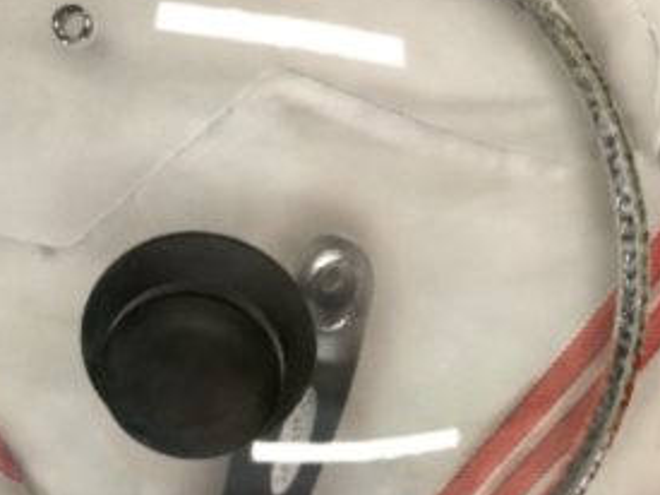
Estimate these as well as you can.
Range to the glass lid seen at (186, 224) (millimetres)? 282
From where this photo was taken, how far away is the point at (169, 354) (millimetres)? 262
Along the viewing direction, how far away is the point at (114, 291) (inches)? 11.1
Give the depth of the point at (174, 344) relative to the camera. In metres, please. 0.261
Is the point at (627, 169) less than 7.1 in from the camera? no
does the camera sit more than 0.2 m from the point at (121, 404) yes
